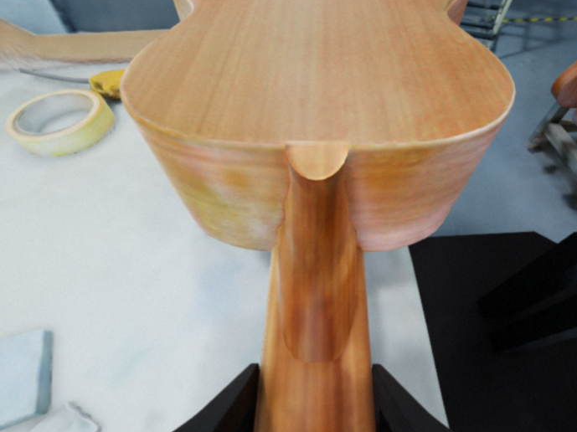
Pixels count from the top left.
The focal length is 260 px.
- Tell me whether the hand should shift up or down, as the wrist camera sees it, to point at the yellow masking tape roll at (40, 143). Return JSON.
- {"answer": "up"}
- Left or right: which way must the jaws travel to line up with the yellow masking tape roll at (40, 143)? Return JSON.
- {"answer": "left"}
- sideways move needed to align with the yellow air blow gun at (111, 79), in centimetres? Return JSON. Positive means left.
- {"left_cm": 25.9}
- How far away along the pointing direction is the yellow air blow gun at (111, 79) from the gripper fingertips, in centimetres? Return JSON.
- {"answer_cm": 31.0}
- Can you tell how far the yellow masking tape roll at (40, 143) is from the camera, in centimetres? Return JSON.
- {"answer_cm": 27.2}
